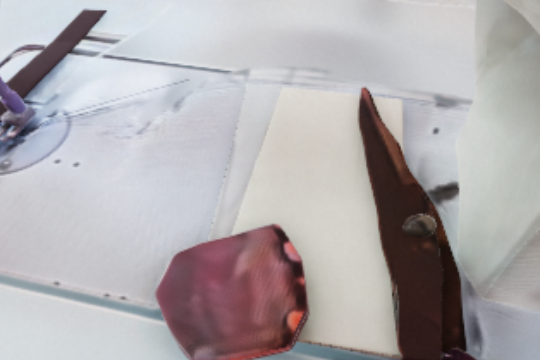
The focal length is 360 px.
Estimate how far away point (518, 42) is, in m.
0.122
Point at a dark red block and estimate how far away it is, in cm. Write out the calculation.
Location: (217, 281)
Edges: (164, 318), (306, 280)
Span in the image = √((306 − 164)² + (318 − 280)²) = 147 px
Physical span ≈ 6.3 cm
Distance from the camera = focal length × physical span ÷ span in the image = 360 × 6.3 ÷ 147 = 15.4 cm
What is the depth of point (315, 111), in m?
0.246
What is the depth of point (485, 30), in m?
0.141
